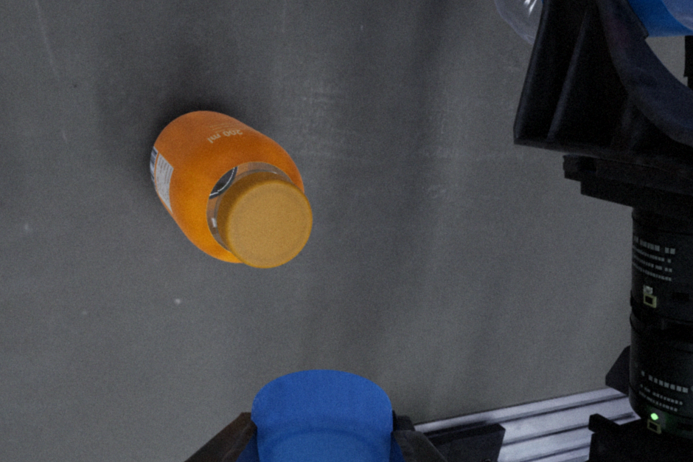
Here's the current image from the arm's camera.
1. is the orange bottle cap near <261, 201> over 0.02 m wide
yes
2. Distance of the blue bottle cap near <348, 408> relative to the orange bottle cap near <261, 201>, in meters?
0.137 m
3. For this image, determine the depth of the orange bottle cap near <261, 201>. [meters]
0.240 m
